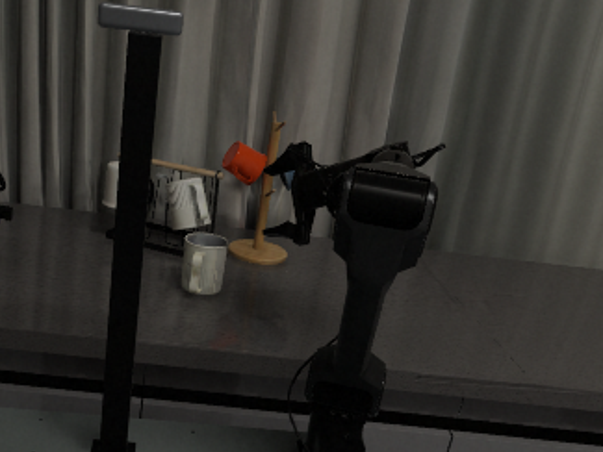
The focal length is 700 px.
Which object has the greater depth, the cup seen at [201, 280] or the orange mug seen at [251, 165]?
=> Of the cup seen at [201, 280] and the orange mug seen at [251, 165], the more remote from the camera is the orange mug.
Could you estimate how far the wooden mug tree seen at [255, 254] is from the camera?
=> The camera sees the wooden mug tree seen at [255, 254] at a depth of 1.50 metres.
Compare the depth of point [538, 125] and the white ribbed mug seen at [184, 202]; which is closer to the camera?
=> In the depth comparison of point [538, 125] and the white ribbed mug seen at [184, 202], the closer one is the white ribbed mug seen at [184, 202].
